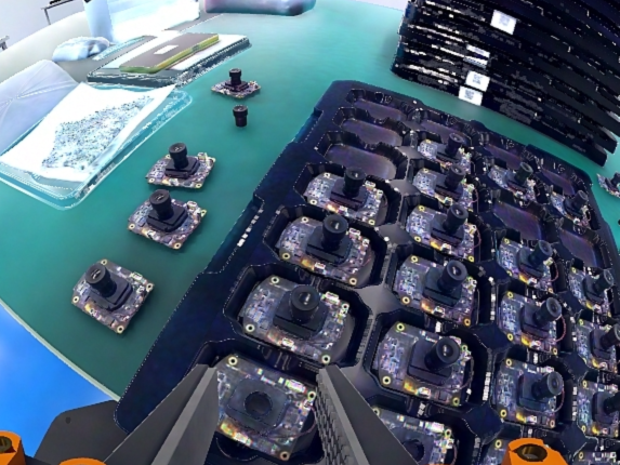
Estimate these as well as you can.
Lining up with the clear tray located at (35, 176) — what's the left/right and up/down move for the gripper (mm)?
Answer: Left 244 millimetres, then up 129 millimetres.
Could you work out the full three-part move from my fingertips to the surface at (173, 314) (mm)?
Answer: Left 51 millimetres, then up 18 millimetres, then forward 57 millimetres.
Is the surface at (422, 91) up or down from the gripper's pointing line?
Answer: Up.
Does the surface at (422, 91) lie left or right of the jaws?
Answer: Right.
